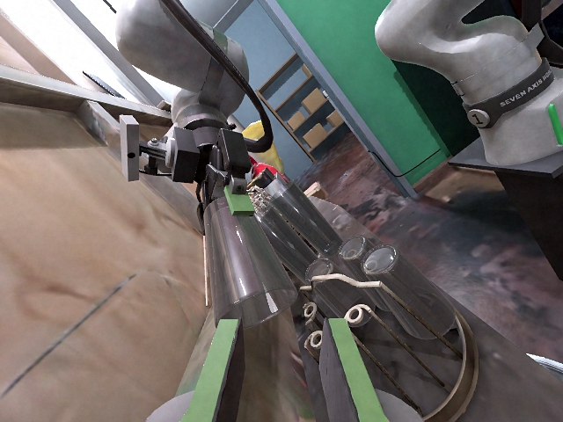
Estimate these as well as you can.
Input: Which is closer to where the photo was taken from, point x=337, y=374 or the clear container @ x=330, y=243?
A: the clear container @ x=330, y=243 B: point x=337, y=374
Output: B: point x=337, y=374
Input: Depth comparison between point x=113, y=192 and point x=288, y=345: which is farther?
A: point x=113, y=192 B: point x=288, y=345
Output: B: point x=288, y=345
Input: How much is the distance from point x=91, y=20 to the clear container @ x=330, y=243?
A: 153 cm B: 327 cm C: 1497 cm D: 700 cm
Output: A: 153 cm
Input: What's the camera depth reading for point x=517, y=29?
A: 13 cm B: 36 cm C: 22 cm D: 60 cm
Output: B: 36 cm
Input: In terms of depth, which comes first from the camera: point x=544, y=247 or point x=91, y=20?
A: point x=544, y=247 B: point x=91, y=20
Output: A: point x=544, y=247
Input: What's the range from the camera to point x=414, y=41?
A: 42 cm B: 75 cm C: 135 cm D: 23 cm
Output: A: 42 cm
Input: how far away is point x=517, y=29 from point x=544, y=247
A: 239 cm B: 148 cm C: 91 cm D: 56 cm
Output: D: 56 cm
